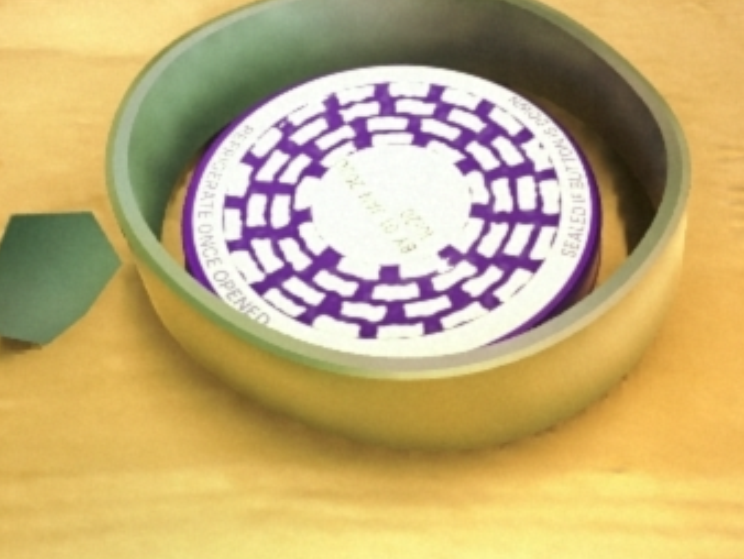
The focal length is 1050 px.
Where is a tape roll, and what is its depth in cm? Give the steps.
Pixel: (423, 410)
Opposite edges: (115, 212), (686, 212)
Apparent size = 686 - 115 = 571 px
Actual size ≈ 7.6 cm
Distance = focal length × actual size / apparent size = 1050 × 7.6 / 571 = 14.0 cm
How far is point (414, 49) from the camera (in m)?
0.191
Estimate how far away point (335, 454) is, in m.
0.146
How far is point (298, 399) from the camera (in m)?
0.139
